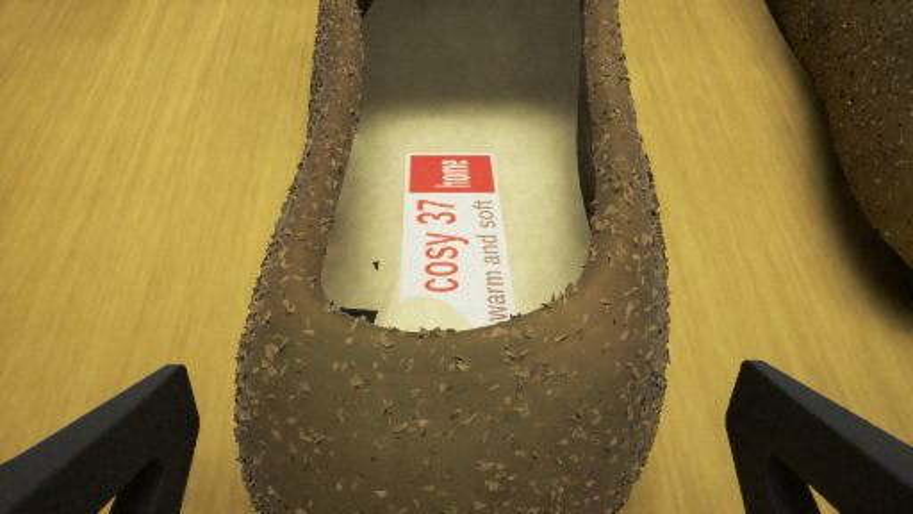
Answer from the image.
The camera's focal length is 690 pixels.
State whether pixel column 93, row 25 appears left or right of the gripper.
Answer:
left
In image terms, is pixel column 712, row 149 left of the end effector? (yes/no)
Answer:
No
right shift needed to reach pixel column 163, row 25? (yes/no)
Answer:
No
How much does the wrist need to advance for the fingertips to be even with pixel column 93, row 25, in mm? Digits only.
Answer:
174
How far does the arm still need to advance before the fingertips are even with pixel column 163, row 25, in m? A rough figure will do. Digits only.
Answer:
0.17
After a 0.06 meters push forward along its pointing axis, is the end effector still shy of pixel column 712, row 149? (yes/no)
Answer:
Yes
